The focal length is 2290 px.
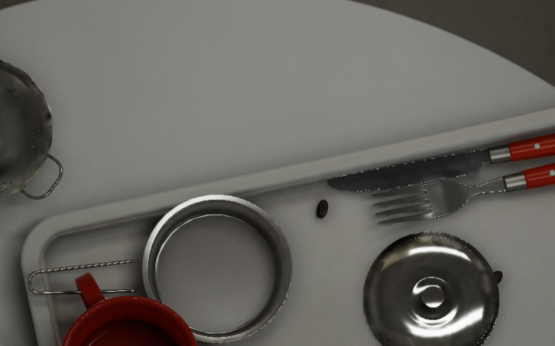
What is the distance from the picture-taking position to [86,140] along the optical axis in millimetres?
1572

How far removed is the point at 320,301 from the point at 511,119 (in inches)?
7.10

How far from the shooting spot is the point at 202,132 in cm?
157.8

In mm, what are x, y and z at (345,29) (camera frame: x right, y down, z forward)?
(48, -101, 1598)

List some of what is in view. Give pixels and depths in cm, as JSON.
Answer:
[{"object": "knife", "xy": [390, 175], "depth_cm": 157.1}, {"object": "small steel pan", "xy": [217, 295], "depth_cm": 155.1}, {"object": "steel colander", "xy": [9, 122], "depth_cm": 156.1}, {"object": "fork", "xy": [444, 202], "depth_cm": 157.2}]

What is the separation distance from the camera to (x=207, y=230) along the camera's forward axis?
5.114 feet

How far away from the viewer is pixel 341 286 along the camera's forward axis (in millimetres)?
1560

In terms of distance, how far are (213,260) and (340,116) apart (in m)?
0.14

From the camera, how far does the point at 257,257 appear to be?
61.32 inches

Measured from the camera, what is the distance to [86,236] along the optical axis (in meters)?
1.55

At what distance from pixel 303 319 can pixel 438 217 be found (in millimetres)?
117

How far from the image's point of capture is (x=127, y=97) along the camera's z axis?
5.182 ft

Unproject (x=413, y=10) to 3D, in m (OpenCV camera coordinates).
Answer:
(0.140, -0.167, 2.350)

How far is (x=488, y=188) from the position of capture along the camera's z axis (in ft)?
5.15

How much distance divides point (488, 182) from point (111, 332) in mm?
278
